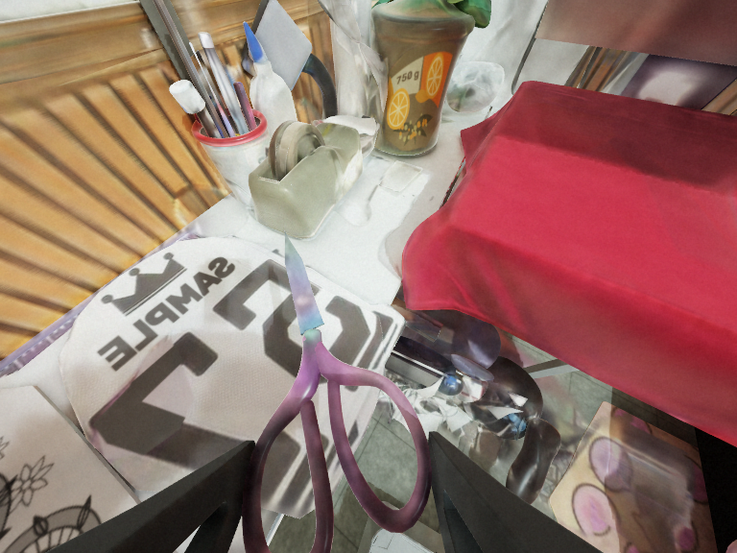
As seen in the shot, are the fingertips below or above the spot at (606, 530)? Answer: In the shot, the fingertips are above the spot at (606, 530).
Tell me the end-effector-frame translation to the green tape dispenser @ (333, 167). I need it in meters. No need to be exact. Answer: Move 0.04 m left, 0.20 m up and 0.23 m forward.
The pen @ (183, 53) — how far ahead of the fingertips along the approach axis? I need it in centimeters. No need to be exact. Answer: The pen @ (183, 53): 15 cm.
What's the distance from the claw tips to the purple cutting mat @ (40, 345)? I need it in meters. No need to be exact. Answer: Looks like 0.35 m.
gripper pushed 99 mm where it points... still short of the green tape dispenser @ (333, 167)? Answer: Yes
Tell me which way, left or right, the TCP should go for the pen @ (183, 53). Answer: The answer is left.
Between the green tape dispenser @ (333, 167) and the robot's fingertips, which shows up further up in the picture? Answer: The green tape dispenser @ (333, 167) is further up in the picture.
